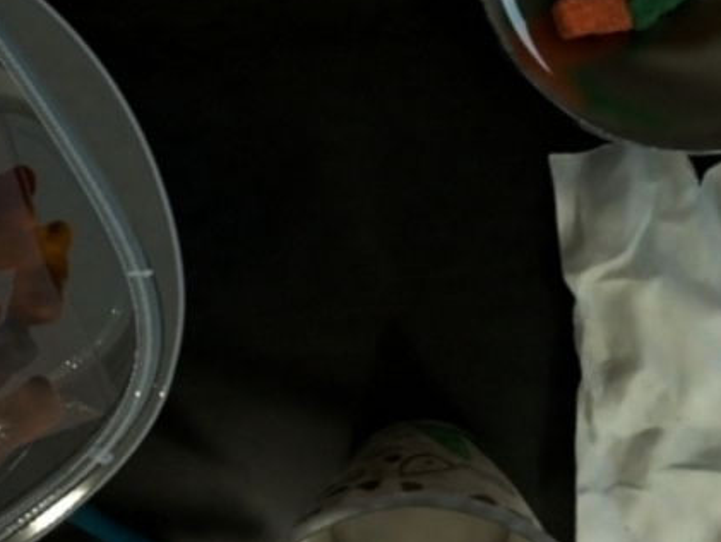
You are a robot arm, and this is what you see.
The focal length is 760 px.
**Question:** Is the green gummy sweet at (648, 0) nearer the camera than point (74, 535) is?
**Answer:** Yes.

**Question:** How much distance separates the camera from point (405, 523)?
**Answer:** 0.257 meters.

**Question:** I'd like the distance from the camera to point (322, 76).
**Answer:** 0.258 meters.

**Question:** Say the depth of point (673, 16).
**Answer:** 0.245 meters.

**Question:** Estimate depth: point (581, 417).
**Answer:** 0.244 meters.

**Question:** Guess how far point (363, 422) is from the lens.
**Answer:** 0.266 meters.

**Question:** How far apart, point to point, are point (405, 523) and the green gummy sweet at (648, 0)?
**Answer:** 0.190 meters.

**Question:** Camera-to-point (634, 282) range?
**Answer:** 0.233 meters.

